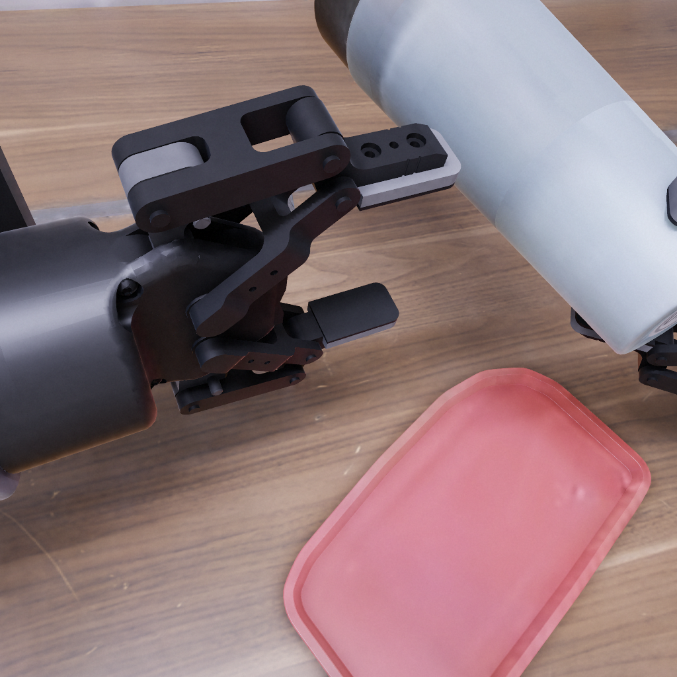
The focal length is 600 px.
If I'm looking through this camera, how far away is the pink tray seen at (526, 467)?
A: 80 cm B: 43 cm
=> B
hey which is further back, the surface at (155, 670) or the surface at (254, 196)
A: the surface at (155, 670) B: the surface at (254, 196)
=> A
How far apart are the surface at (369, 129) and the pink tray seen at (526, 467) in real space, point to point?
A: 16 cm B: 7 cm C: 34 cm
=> C
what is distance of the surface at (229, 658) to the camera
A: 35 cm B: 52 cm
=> A
